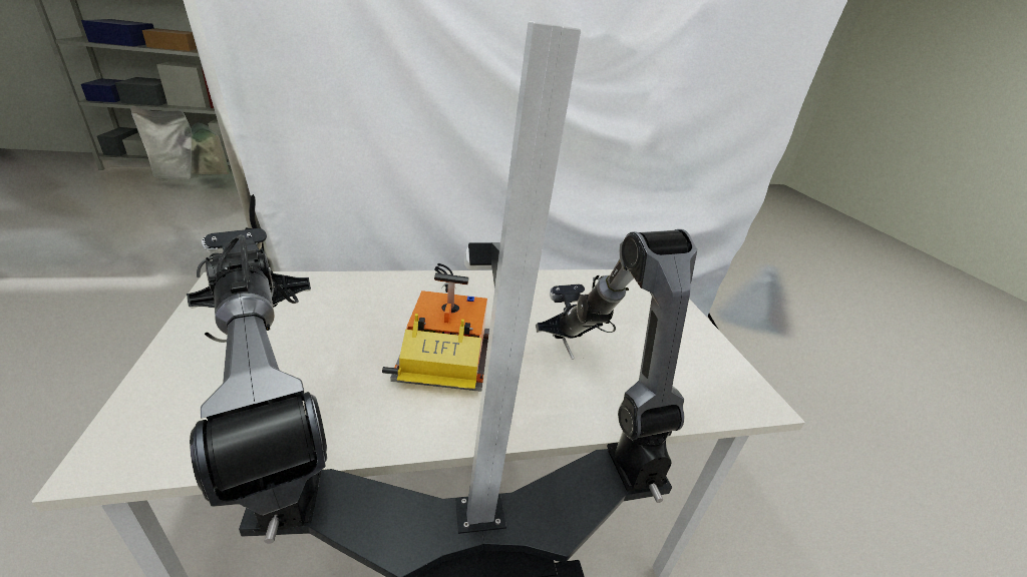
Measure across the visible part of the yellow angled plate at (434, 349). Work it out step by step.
Physical size ~ 16.6 cm
Edge pixels: (402, 346), (479, 355)
Size in pixels = sqrt((479 - 402)**2 + (355 - 346)**2) = 78 px
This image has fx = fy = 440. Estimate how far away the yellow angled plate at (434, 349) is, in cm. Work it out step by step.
Depth = focal length * physical size / size in pixels = 440 * 16.6 / 78 = 93.6 cm
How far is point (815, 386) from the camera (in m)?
2.31
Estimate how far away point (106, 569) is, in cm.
126.3
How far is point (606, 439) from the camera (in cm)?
90.4
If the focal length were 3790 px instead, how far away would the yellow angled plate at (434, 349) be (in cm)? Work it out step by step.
Depth = focal length * physical size / size in pixels = 3790 * 16.6 / 78 = 806.6 cm
